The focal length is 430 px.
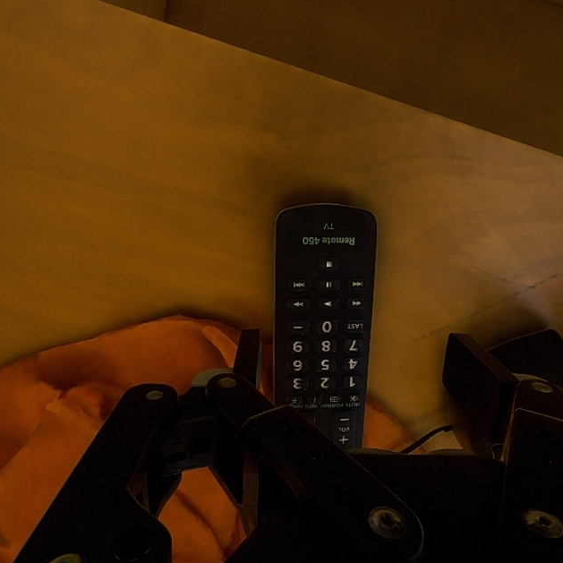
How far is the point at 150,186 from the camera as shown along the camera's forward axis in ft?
0.707

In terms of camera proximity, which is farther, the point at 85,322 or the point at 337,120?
the point at 85,322

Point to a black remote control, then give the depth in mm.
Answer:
(335,331), 218 mm

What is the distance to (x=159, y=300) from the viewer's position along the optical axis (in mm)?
245

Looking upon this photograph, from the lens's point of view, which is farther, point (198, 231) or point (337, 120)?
point (198, 231)

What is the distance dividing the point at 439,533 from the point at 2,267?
250 millimetres

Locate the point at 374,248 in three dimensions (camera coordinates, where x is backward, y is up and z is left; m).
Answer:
(-0.211, 0.016, -0.046)

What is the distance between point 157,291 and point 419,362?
0.531 ft

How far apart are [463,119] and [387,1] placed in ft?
0.407

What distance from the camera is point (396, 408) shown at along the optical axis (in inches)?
10.99

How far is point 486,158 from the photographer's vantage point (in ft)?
0.678

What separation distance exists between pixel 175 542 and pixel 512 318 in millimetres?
227

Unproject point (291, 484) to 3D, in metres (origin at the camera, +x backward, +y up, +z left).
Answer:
(-0.082, -0.038, -0.002)

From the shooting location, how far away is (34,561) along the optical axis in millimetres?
65

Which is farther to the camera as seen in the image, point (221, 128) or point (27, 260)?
point (27, 260)

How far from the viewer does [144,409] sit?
0.337 feet

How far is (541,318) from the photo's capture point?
0.246 metres

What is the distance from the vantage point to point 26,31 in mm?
185
